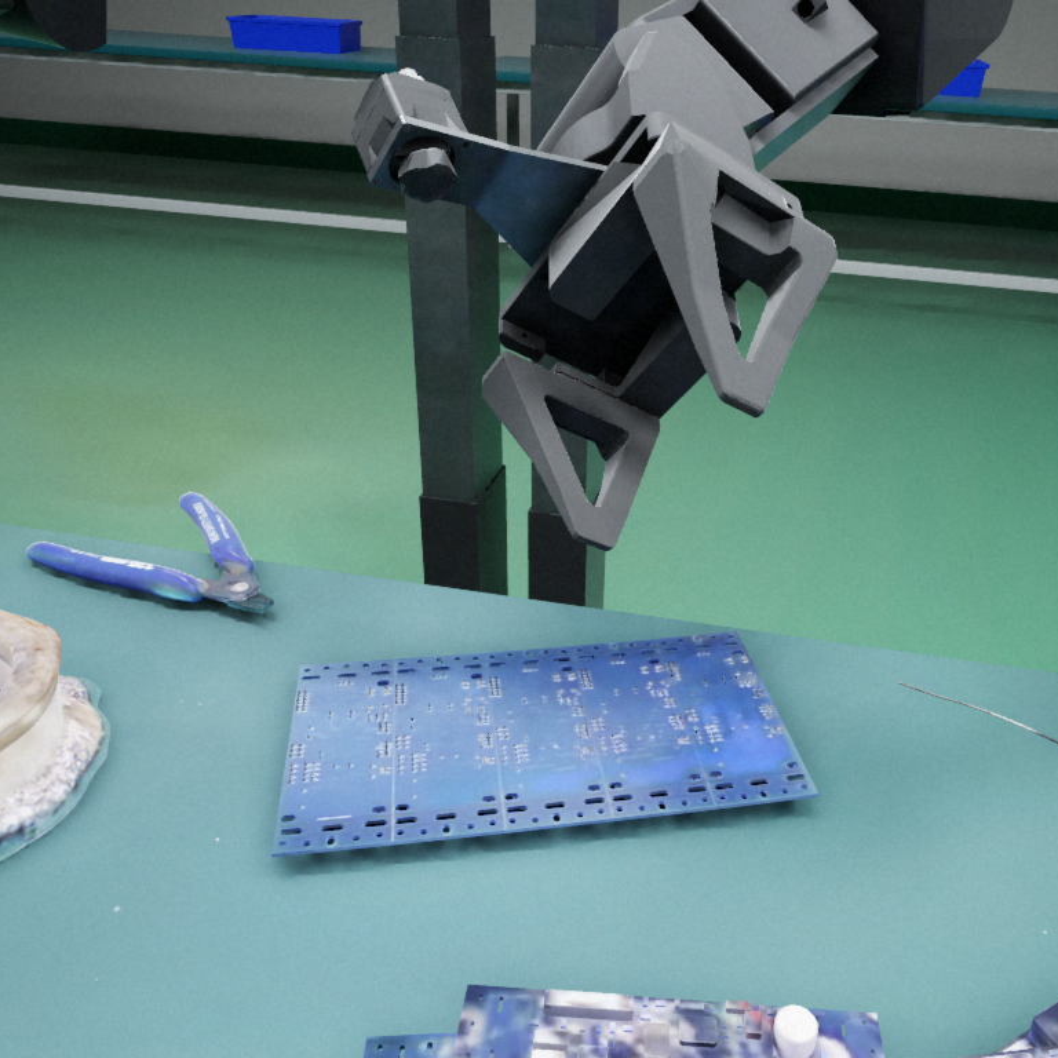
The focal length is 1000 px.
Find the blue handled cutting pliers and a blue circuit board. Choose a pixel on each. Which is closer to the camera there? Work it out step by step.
Blue handled cutting pliers: at (215, 531), depth ≈ 50.3 cm
Blue circuit board: at (591, 721), depth ≈ 39.0 cm
Comparison: 39.0 < 50.3
Closer to the camera: blue circuit board
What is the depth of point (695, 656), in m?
0.431
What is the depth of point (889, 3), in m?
0.500
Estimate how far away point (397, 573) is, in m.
1.859
